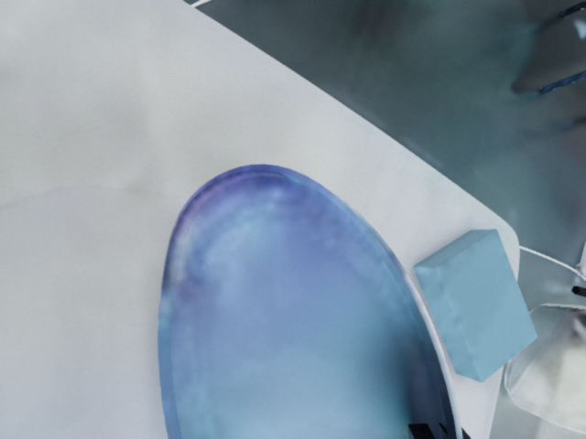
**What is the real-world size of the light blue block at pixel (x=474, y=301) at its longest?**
5.6 inches.

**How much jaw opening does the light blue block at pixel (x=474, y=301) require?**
4.0 inches.

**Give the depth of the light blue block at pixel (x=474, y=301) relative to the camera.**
18.4 inches.

